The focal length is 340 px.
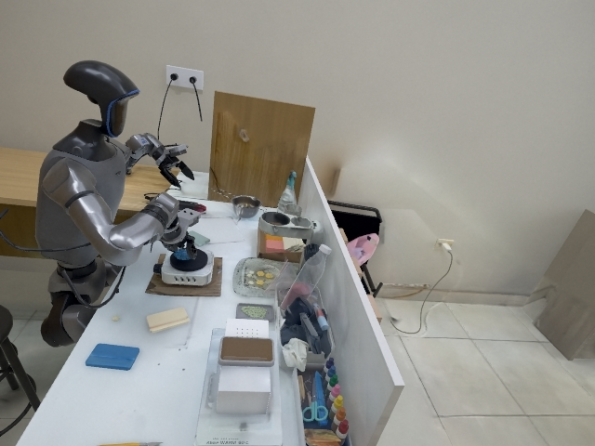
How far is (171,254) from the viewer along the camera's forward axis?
992mm

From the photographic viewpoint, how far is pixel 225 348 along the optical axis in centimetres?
60.1

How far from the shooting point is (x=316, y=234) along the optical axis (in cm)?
94.7

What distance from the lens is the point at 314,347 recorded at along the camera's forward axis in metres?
0.721

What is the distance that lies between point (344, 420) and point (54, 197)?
0.688 meters

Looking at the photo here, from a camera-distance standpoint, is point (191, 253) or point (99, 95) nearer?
point (99, 95)

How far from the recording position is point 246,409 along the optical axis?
0.569 metres

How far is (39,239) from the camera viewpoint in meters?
0.784

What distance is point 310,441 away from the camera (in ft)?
1.898

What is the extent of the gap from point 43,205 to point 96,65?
12.83 inches

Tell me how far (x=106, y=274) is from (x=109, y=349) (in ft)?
1.269

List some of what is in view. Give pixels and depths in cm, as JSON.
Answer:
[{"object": "black cloth", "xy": [285, 334], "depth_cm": 77.0}, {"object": "clear plastic bottle", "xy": [316, 270], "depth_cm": 85.5}, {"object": "white box", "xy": [255, 385], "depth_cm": 56.0}, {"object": "cream slab", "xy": [170, 318], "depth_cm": 83.2}, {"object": "teal scissors", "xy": [313, 404], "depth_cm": 67.7}]

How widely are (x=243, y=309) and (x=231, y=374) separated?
33.4cm

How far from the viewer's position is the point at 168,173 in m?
1.092

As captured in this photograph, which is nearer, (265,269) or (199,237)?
(265,269)

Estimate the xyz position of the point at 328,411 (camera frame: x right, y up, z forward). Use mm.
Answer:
(63, -380, 683)

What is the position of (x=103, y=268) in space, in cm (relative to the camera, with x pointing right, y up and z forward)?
(-56.5, -13.1, 98.5)
